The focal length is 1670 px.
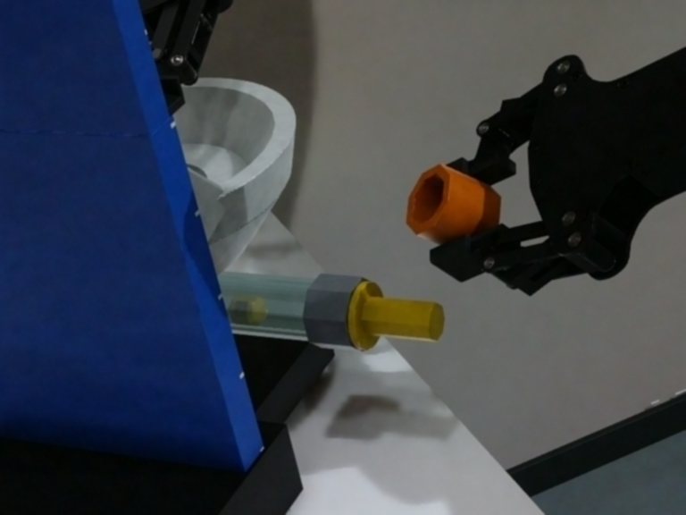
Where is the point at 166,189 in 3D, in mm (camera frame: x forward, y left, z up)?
(585, 62, 24)

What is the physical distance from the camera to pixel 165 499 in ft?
2.103

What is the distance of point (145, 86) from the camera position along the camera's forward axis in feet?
1.867

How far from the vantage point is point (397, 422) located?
0.713m

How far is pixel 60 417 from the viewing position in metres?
0.677

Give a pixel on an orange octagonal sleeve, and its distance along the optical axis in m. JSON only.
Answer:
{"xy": [445, 219], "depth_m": 0.651}

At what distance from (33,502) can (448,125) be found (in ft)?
2.809

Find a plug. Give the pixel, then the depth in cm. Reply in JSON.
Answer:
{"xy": [368, 322], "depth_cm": 67.3}

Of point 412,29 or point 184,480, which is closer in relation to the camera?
point 184,480

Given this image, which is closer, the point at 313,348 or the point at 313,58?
the point at 313,348

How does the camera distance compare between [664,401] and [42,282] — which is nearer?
[42,282]

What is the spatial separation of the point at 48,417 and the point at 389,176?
2.637 feet

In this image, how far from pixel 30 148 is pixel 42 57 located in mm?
41

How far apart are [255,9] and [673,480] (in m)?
0.644

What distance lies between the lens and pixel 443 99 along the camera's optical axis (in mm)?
1446

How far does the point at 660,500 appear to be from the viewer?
5.294ft

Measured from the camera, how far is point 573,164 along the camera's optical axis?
0.625 metres

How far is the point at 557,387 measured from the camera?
5.324 ft

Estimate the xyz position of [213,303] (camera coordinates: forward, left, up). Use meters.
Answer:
(0.617, 0.048, -0.017)
